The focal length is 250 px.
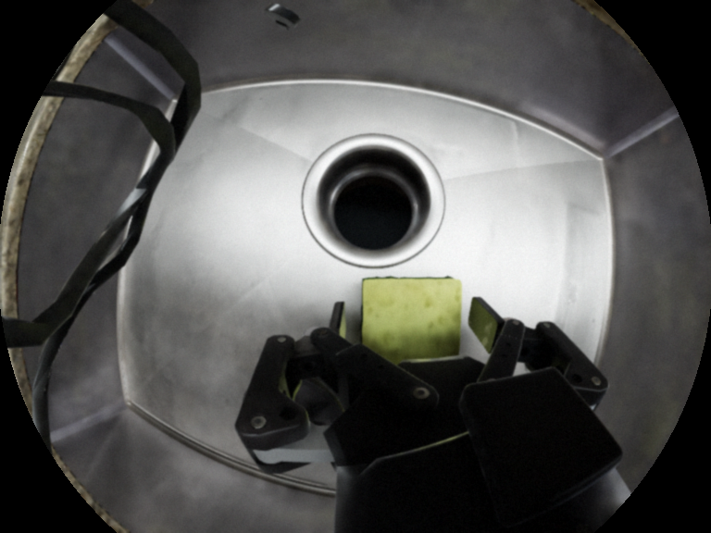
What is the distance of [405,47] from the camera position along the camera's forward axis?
5.37 inches

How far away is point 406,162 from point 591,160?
0.739 ft

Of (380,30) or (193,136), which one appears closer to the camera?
(380,30)

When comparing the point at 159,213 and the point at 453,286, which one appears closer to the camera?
the point at 453,286

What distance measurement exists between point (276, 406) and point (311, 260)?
0.13 meters

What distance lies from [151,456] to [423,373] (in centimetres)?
27.3

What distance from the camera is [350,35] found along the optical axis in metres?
0.13

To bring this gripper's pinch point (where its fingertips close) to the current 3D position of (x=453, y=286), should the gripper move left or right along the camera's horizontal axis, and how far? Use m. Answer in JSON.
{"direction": "right", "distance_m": 0.030}

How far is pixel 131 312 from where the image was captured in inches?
7.38

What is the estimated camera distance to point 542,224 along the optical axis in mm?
172

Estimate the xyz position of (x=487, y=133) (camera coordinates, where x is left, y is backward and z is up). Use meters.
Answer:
(-0.119, -0.178, 0.120)

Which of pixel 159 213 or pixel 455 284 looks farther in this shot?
pixel 159 213

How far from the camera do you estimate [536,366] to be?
102mm

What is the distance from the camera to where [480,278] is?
17.5 centimetres

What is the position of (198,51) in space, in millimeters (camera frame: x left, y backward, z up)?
(147, -133, 201)

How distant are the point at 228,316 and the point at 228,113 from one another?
19.9 cm

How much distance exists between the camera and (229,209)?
0.621ft

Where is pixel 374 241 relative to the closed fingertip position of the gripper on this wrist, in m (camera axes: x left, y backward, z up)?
(0.012, -0.145, 0.058)

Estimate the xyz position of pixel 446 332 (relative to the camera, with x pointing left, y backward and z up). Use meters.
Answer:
(-0.062, -0.156, -0.045)

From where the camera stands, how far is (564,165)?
0.17 m

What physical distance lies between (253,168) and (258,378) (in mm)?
176

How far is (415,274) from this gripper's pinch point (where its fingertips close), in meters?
0.03

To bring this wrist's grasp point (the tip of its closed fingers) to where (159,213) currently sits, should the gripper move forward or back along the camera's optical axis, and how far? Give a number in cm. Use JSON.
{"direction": "forward", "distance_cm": 2.3}

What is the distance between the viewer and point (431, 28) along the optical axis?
111 mm

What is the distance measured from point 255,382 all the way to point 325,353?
0.03 m
